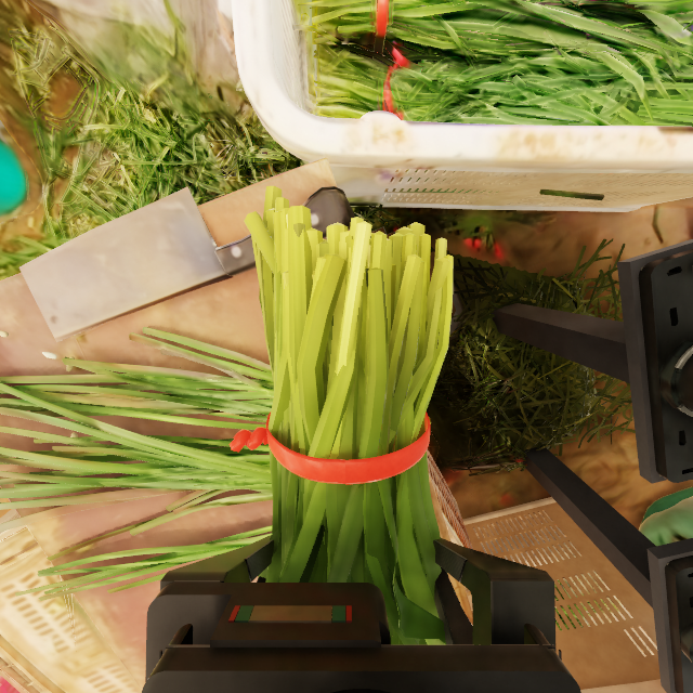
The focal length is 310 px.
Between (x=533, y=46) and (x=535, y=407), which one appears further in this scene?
(x=535, y=407)

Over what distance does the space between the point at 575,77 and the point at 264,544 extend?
0.468m

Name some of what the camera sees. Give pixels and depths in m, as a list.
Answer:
- steel cleaver [108,280]: 0.250 m
- green onion [225,482]: 0.279 m

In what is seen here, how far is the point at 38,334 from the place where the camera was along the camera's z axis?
0.263 metres

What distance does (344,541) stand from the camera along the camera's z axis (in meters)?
0.121

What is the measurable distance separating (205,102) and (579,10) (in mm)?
476

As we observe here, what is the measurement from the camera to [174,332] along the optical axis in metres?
0.262

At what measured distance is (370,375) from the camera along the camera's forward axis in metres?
0.098

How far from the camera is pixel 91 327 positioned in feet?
0.848

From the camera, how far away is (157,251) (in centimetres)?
24.4

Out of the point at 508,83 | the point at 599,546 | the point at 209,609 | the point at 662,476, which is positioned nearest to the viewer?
the point at 209,609

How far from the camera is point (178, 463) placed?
269mm

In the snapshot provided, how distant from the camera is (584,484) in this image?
504 mm

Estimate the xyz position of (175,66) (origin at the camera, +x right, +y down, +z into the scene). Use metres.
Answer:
(-0.243, -0.398, 0.434)

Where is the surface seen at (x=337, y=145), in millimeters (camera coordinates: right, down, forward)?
(-7, -154, 234)

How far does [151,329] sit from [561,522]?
2.796ft

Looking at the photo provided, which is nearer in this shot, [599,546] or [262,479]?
[262,479]

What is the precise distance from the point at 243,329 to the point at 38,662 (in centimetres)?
52.7
